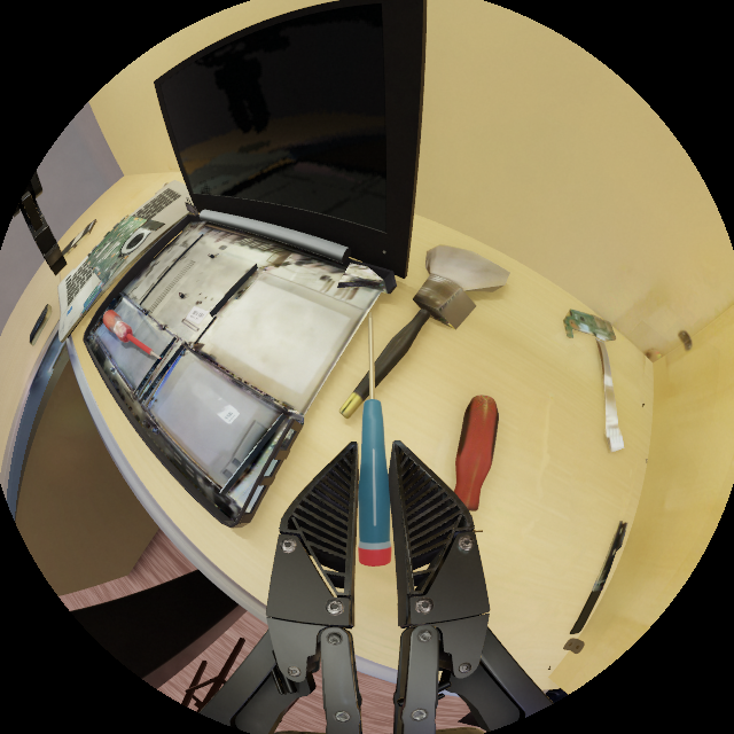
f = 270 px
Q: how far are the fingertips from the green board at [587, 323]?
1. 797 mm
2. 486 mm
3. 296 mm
3. 296 mm
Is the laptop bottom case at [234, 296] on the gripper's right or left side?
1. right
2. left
2. left
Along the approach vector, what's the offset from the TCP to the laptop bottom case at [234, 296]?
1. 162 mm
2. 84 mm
1. 162 mm
